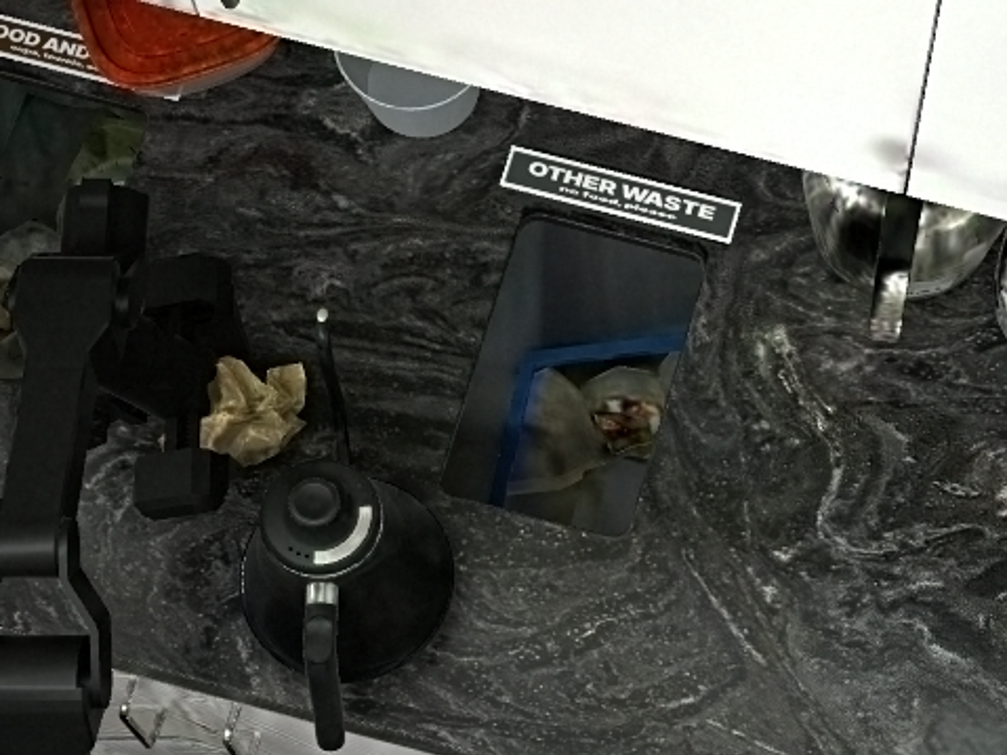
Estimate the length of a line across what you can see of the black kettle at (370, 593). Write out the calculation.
Actual size: about 14.7 cm
Opposite edges: (269, 653), (449, 548)
Apparent size = sqrt((449 - 269)^2 + (653 - 548)^2) = 208 px
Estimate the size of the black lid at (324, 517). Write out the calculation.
Actual size: about 8.1 cm
Opposite edges: (259, 517), (382, 517)
Apparent size = 382 - 259 = 123 px
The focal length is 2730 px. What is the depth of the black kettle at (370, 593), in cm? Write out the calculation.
Depth = focal length * actual size / apparent size = 2730 * 14.7 / 208 = 192.9 cm
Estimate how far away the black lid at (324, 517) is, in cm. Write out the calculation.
Depth = focal length * actual size / apparent size = 2730 * 8.1 / 123 = 179.8 cm
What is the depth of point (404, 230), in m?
2.056
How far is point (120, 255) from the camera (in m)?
1.786
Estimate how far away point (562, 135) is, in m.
2.086
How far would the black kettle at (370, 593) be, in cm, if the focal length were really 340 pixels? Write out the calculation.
Depth = focal length * actual size / apparent size = 340 * 14.7 / 208 = 24.0 cm
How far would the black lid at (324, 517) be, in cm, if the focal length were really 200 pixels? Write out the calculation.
Depth = focal length * actual size / apparent size = 200 * 8.1 / 123 = 13.2 cm
